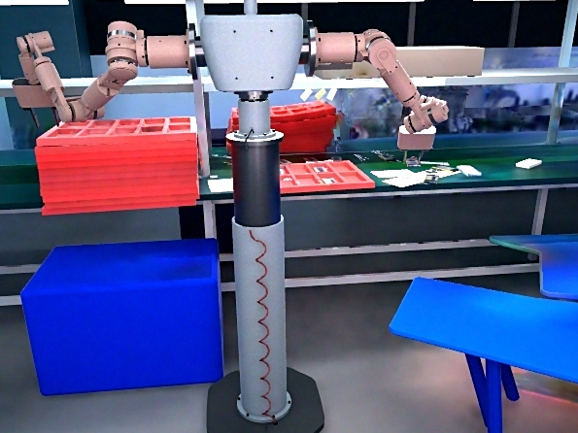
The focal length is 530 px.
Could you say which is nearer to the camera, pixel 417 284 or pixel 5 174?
pixel 417 284

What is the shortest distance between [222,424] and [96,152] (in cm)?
111.2

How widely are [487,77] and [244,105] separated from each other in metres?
1.430

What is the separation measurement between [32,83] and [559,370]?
199.5cm

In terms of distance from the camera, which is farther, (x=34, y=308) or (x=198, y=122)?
(x=198, y=122)

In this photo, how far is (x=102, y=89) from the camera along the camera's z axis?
1.617 metres

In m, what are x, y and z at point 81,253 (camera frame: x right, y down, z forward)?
(-0.912, 0.164, 2.307)

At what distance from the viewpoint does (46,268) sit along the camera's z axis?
2.171 m

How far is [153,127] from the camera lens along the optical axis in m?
2.133

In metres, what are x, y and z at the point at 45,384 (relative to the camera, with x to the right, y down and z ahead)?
(-0.986, 0.681, 2.126)

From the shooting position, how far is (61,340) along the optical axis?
2067mm

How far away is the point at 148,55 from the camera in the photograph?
1.534m

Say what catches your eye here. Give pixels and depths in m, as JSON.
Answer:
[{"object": "blue plastic bin", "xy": [118, 294], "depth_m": 2.030}, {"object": "red tray", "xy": [169, 128], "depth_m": 2.143}, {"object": "stacked tray", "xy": [135, 187], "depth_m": 2.031}]

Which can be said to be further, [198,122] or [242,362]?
[198,122]

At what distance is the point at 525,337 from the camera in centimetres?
179.0

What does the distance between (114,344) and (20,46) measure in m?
1.152

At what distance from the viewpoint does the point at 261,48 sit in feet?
4.979

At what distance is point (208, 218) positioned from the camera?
2540 mm
